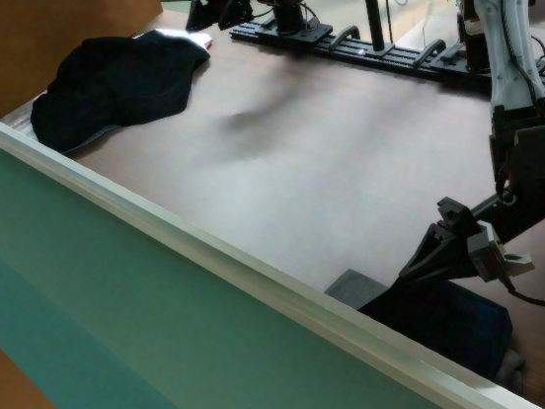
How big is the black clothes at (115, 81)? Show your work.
Physical size: about 45.9 cm
Opposite edges: (31, 112), (205, 50)
Size in the image = sqrt((205 - 31)^2 + (112 - 50)^2) = 185 px
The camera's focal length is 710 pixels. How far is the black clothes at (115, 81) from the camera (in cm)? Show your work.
Distance from the camera = focal length * physical size / size in the image = 710 * 45.9 / 185 = 176.2 cm
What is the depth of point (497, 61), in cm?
88.6
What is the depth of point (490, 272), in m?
0.781
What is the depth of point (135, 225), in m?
0.780
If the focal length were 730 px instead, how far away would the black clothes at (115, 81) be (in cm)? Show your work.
Distance from the camera = focal length * physical size / size in the image = 730 * 45.9 / 185 = 181.1 cm
